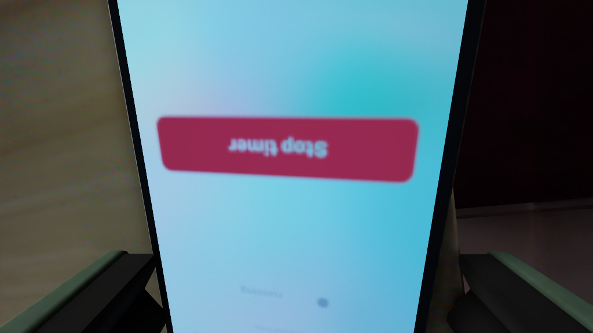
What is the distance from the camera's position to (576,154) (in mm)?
635

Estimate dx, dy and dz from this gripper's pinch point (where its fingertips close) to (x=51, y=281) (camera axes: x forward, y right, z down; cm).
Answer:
(1.8, -10.1, 1.8)

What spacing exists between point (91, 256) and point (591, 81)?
1.003 m

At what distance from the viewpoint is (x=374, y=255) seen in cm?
5.3

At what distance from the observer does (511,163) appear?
0.668m

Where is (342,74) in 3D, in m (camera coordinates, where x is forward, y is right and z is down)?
(0.045, 0.009, -0.018)

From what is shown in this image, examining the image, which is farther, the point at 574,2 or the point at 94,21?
the point at 574,2

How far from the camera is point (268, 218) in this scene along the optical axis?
0.182ft

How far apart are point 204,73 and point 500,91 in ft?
2.747

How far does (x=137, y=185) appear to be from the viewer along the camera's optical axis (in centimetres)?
7.3

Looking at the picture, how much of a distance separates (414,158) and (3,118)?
0.124 meters

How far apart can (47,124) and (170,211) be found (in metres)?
0.054

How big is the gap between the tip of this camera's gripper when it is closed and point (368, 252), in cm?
2.6

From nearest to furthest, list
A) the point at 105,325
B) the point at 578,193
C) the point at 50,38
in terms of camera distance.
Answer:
1. the point at 105,325
2. the point at 50,38
3. the point at 578,193

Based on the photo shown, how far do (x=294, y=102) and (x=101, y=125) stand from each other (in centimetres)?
6.3

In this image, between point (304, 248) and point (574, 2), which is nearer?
point (304, 248)

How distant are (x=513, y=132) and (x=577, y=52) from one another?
0.223 m

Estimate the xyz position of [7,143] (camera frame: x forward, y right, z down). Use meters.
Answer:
(0.078, -0.098, -0.008)

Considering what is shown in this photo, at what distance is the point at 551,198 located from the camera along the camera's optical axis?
26.50 inches

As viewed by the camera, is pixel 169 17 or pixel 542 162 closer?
pixel 169 17

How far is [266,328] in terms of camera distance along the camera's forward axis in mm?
64

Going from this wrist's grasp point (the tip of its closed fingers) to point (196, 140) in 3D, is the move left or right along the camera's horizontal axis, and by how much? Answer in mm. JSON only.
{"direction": "left", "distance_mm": 26}

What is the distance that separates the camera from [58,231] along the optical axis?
0.085 metres

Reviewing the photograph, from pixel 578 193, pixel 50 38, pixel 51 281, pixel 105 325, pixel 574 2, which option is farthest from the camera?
pixel 578 193

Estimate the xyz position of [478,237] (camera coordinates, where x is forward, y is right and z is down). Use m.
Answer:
(0.591, 0.466, 0.183)

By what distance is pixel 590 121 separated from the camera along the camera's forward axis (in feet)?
2.006

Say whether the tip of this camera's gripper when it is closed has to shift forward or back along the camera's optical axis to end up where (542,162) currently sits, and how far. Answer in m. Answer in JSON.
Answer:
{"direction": "forward", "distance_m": 0.580}
